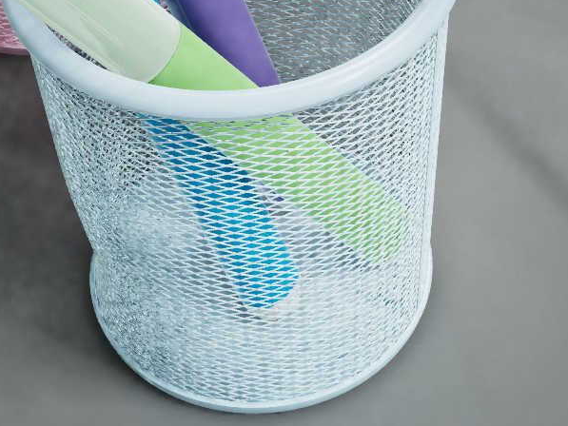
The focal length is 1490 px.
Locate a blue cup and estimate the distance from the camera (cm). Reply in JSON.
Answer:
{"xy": [303, 363], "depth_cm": 32.2}

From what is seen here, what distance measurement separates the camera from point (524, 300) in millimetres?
351

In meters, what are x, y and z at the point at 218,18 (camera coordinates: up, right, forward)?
(0.040, -0.014, 0.308)

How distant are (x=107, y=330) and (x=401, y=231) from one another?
0.08 metres

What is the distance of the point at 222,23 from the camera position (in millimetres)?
309

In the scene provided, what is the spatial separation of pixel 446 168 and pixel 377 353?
6.2cm

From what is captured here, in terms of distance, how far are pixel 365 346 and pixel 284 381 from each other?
0.068ft

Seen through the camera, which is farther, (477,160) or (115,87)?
(477,160)

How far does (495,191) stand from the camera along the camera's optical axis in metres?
0.37

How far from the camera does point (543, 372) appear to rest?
338 millimetres

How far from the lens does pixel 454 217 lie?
0.37 metres

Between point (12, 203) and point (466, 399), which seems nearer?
point (466, 399)

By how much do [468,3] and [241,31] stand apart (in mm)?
120

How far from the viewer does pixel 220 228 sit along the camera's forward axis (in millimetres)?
285

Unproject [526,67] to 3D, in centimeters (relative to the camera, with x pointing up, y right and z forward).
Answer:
(3.9, 6.5, 40.0)

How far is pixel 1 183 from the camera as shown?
1.251ft

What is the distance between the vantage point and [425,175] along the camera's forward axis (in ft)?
1.02
